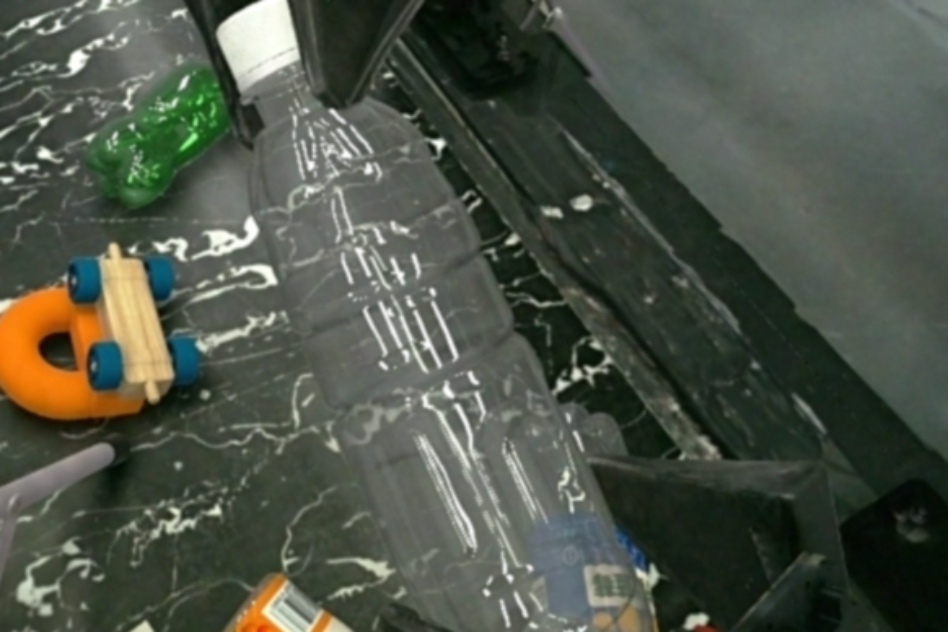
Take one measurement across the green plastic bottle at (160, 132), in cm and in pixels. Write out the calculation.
Actual size ≈ 5.6 cm
Edges: (136, 102), (186, 164)
Size in pixels = √((186 - 136)² + (164 - 102)²) = 80 px
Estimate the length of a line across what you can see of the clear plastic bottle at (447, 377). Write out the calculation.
Actual size ≈ 6.0 cm
Edges: (334, 430), (526, 340)
Size in pixels = √((526 - 334)² + (430 - 340)²) = 212 px
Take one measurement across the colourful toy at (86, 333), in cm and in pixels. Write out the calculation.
Actual size ≈ 9.7 cm
Edges: (67, 272), (111, 415)
Size in pixels = √((111 - 67)² + (415 - 272)²) = 150 px
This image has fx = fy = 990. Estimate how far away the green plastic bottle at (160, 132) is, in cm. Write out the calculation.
Depth = focal length × actual size / size in pixels = 990 × 5.6 / 80 = 69.3 cm
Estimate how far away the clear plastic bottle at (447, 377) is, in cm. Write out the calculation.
Depth = focal length × actual size / size in pixels = 990 × 6.0 / 212 = 28.0 cm
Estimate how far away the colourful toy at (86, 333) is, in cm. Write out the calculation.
Depth = focal length × actual size / size in pixels = 990 × 9.7 / 150 = 64.0 cm
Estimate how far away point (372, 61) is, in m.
0.286
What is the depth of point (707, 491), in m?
0.308
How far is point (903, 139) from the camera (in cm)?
84.5
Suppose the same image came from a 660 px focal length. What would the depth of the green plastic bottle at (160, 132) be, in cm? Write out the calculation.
Depth = focal length × actual size / size in pixels = 660 × 5.6 / 80 = 46.2 cm
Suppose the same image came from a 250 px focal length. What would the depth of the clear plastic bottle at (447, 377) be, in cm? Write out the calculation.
Depth = focal length × actual size / size in pixels = 250 × 6.0 / 212 = 7.1 cm
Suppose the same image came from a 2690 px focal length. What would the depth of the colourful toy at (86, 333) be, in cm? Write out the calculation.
Depth = focal length × actual size / size in pixels = 2690 × 9.7 / 150 = 174.0 cm
